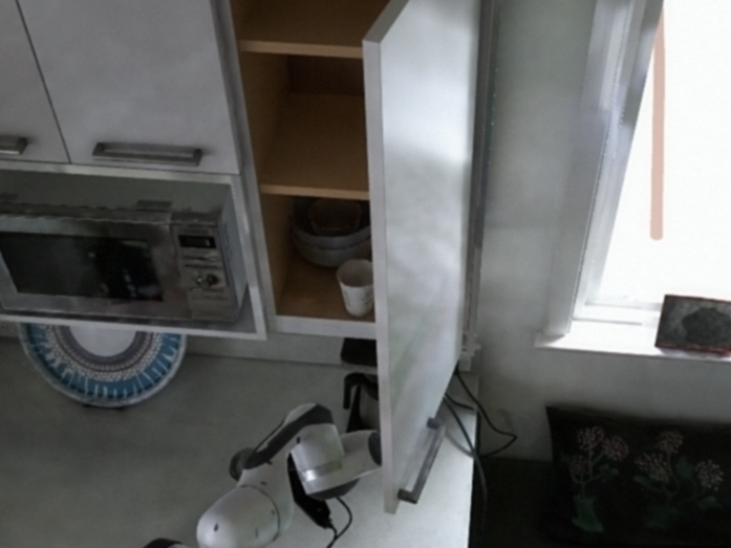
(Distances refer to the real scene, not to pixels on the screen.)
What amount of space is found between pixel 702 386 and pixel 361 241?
3.478ft

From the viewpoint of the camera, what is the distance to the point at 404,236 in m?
1.232

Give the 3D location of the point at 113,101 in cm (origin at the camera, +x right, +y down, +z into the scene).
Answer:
(-39.5, -27.1, 152.6)

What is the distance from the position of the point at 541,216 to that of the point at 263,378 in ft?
2.824

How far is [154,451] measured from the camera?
232.0cm

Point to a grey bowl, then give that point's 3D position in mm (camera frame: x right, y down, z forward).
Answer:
(351, 251), at (-27, -44, 1921)

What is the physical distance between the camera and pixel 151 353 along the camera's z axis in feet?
7.794

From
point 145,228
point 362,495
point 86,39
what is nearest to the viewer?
point 86,39

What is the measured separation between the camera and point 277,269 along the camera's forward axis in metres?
1.859

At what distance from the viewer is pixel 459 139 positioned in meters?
1.407

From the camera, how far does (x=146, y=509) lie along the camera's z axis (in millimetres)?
2204

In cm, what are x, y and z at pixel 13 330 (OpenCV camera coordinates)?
(-93.3, 15.2, 256.1)

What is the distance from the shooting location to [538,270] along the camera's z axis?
2184 mm

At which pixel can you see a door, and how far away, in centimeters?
(117, 31), 143.4 centimeters

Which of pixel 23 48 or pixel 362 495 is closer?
pixel 23 48

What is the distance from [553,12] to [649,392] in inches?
44.86

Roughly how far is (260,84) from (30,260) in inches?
22.81

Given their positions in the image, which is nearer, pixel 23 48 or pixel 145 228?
pixel 23 48

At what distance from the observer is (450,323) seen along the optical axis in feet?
5.504
